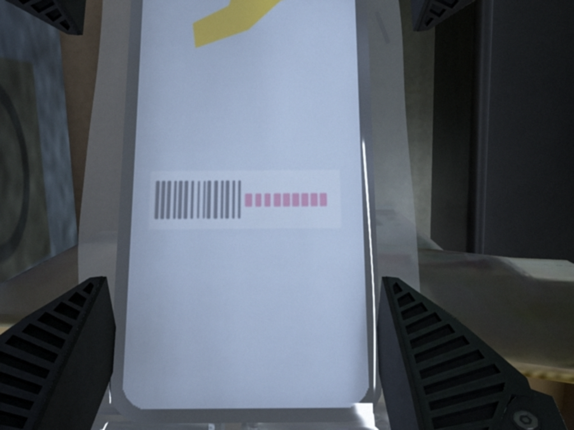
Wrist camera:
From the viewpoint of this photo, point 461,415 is 11.9 centimetres away.
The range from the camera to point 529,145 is 77.8 centimetres.
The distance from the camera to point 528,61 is 76.0 centimetres.
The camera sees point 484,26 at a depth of 75.4 centimetres.
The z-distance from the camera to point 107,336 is 15.9 centimetres.
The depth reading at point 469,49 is 78.5 centimetres.
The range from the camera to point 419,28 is 17.0 centimetres.
